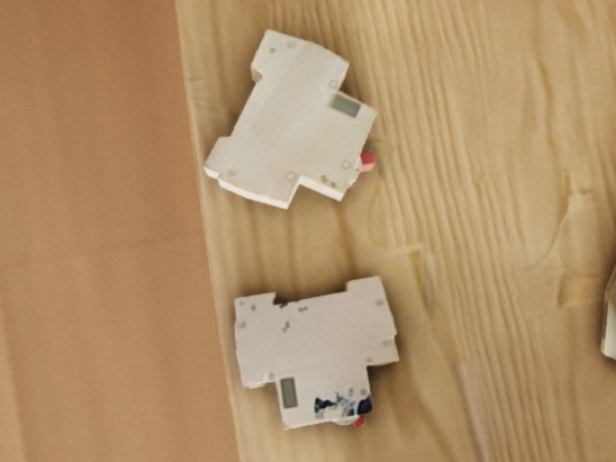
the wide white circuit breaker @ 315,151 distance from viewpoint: 61 cm
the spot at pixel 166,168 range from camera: 108 cm
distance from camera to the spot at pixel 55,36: 108 cm
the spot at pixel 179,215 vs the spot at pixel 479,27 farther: The spot at pixel 179,215
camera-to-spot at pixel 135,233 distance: 107 cm
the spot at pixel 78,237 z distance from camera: 107 cm
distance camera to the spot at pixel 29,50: 108 cm
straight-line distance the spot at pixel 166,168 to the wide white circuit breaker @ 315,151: 48 cm
